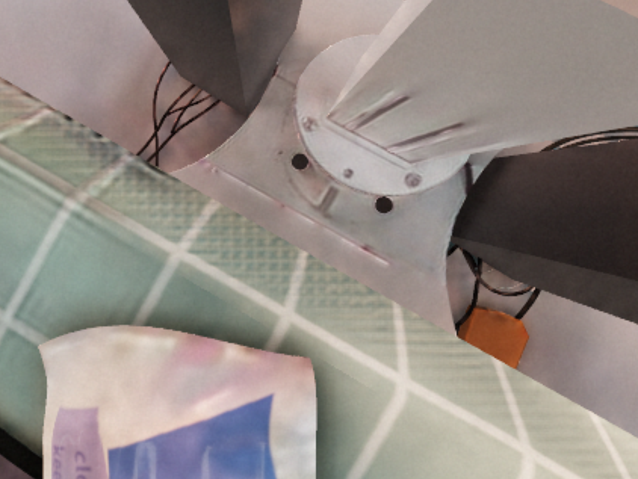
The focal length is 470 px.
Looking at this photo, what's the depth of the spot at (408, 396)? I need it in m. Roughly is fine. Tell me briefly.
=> Depth: 0.16 metres.
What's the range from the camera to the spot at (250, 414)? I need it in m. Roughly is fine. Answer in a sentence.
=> That's 0.13 metres.
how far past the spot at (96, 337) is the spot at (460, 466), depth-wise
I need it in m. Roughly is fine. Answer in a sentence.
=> Depth difference is 0.03 metres.
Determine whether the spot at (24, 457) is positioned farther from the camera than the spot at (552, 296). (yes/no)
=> no
